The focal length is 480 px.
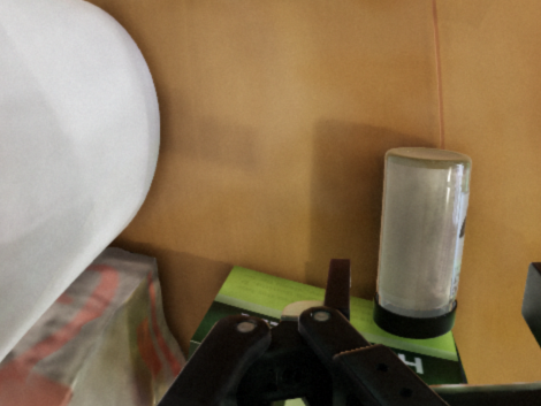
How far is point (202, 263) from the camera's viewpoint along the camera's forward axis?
0.286m

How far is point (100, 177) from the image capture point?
0.189 metres

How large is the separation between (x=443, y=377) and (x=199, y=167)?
171mm

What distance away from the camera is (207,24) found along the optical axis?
0.248 metres

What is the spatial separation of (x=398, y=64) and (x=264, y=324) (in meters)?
0.171

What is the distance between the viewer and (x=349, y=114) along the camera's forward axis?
248mm

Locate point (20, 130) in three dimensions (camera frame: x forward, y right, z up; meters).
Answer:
(0.129, -0.074, 0.021)

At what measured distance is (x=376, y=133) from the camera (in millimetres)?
248

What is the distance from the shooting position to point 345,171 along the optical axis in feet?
0.840

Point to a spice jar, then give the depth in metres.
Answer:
(433, 205), 0.209 metres

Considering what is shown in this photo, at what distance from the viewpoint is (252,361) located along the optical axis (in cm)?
10.8

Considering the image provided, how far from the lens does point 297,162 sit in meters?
0.259

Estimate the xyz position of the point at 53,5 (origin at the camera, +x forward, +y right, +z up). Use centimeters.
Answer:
(17.5, -9.1, 8.0)
